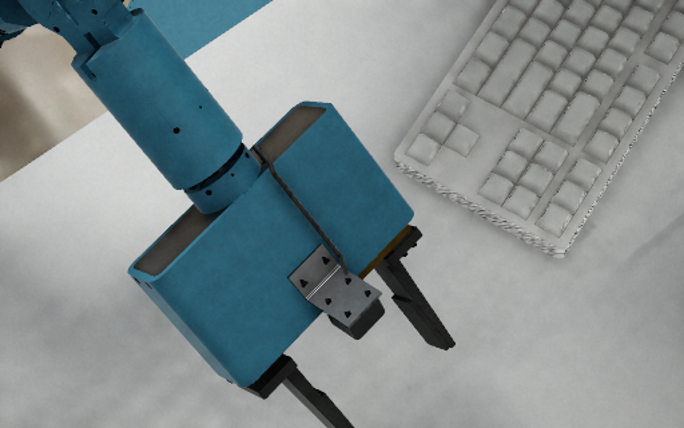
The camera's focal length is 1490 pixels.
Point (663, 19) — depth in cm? 104.0 cm.
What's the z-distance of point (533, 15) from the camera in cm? 104.8 cm.
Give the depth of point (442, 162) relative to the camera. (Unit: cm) 101.3 cm.
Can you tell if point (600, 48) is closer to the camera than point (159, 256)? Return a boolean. False
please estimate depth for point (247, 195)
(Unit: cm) 79.8 cm.
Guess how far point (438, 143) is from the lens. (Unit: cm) 102.3 cm.
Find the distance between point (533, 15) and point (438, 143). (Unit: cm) 11.7 cm.
